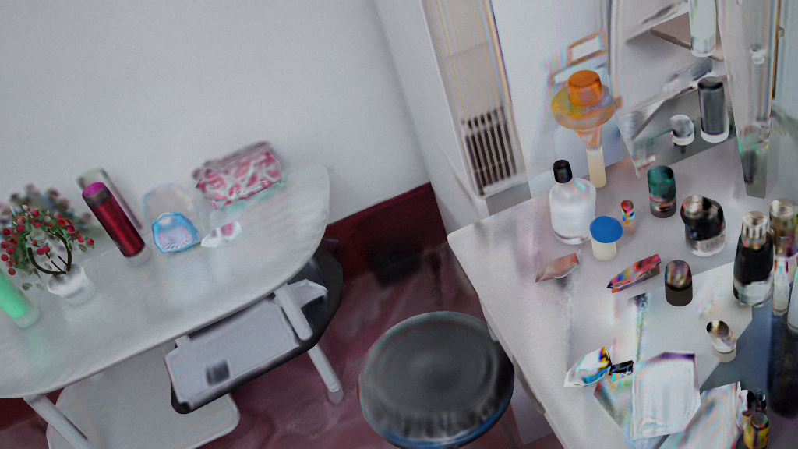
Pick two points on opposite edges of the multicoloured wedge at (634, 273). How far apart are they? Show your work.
Actual span ≈ 9.5 cm
Edges: (607, 285), (660, 262)
Apparent span = √((660 − 607)² + (285 − 262)²) = 58 px
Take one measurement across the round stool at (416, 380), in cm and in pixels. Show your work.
Actual span ≈ 32.8 cm
Edges: (356, 380), (514, 380)
Apparent span = 514 − 356 = 158 px
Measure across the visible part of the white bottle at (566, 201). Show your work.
Actual span ≈ 8.0 cm
Edges: (549, 201), (595, 203)
Apparent span = √((595 − 549)² + (203 − 201)²) = 46 px
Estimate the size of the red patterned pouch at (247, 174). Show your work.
Actual span ≈ 20.9 cm
Edges: (201, 192), (279, 163)
Apparent span = √((279 − 201)² + (192 − 163)²) = 83 px
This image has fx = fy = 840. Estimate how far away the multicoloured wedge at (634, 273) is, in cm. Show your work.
Distance = focal length × actual span ÷ apparent span = 840 × 9.5 ÷ 58 = 137.6 cm
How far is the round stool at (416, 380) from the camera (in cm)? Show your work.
Distance = focal length × actual span ÷ apparent span = 840 × 32.8 ÷ 158 = 174.4 cm
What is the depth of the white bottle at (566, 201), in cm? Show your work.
Distance = focal length × actual span ÷ apparent span = 840 × 8.0 ÷ 46 = 146.1 cm
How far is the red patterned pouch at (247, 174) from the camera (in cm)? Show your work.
Distance = focal length × actual span ÷ apparent span = 840 × 20.9 ÷ 83 = 211.5 cm
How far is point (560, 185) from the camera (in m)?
1.485
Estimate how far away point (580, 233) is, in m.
1.523
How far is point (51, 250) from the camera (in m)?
2.072
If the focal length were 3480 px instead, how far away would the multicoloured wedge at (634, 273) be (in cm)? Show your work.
Distance = focal length × actual span ÷ apparent span = 3480 × 9.5 ÷ 58 = 570.0 cm
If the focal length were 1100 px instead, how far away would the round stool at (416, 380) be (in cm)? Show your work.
Distance = focal length × actual span ÷ apparent span = 1100 × 32.8 ÷ 158 = 228.4 cm
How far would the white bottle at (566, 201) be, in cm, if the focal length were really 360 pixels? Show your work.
Distance = focal length × actual span ÷ apparent span = 360 × 8.0 ÷ 46 = 62.6 cm
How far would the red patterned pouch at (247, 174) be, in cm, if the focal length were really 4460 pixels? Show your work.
Distance = focal length × actual span ÷ apparent span = 4460 × 20.9 ÷ 83 = 1123.1 cm
